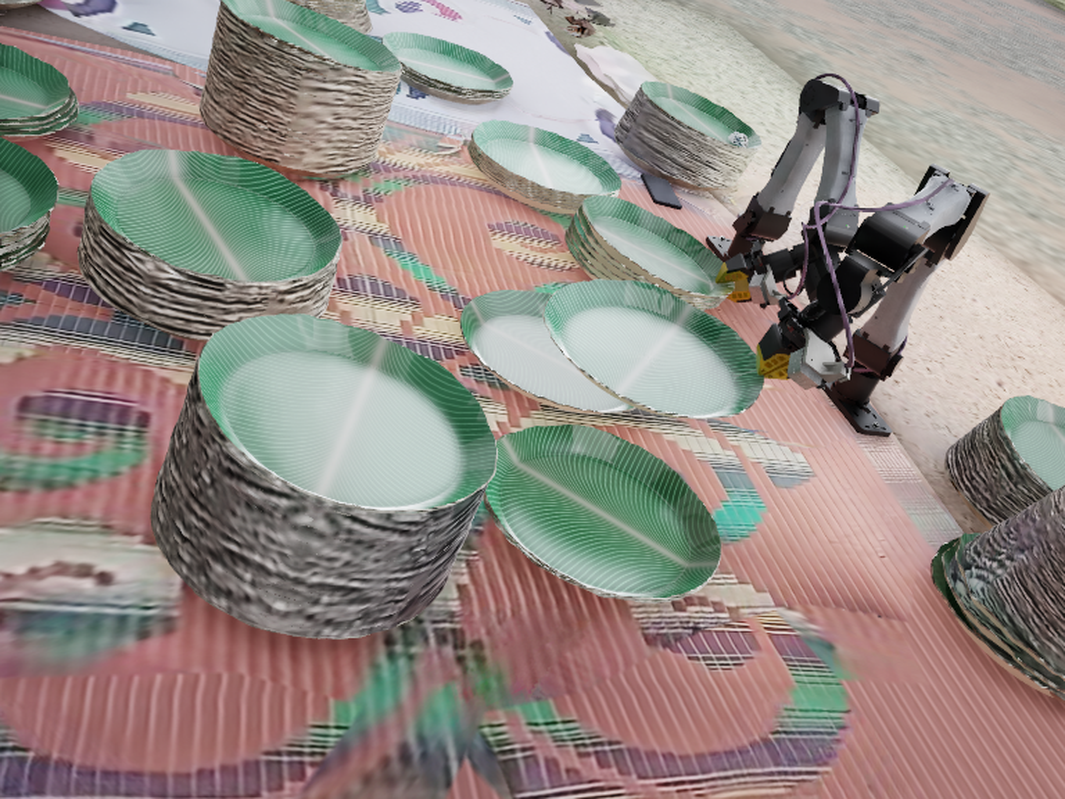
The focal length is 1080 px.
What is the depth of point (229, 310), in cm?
137.2
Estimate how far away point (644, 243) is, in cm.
204.1
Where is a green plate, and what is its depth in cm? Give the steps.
Position in the image: (637, 329)
Edges: (551, 294), (752, 406)
Size in pixels = √((752 - 551)² + (406 - 294)²) = 230 px
Real size ≈ 32.1 cm
Distance from the camera = focal length · real size / size in pixels = 1080 · 32.1 / 230 = 150.7 cm
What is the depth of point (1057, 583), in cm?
135.1
